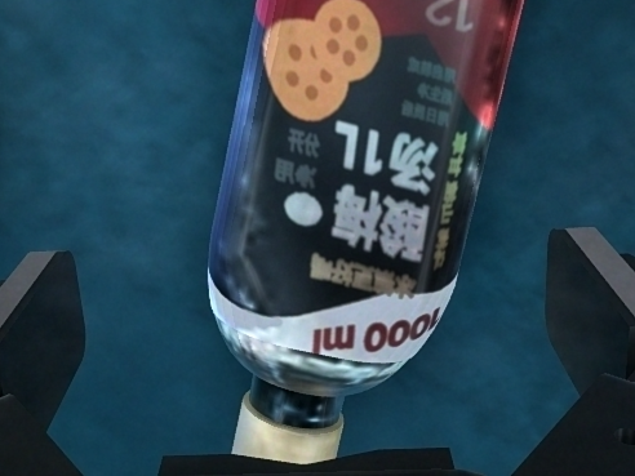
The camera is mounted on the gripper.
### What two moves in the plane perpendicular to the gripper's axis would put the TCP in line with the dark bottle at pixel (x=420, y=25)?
25 millimetres right, then 40 millimetres up

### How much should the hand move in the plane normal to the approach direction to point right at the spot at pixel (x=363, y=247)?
13 millimetres right, then 13 millimetres down

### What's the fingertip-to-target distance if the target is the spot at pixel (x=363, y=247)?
roughly 46 millimetres

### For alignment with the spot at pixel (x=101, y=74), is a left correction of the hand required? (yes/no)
yes

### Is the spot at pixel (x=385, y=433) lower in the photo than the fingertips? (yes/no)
yes

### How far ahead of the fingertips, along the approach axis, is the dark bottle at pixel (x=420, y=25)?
roughly 52 millimetres

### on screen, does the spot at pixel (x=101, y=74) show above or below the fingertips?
above

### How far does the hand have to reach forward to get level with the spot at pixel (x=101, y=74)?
roughly 113 millimetres

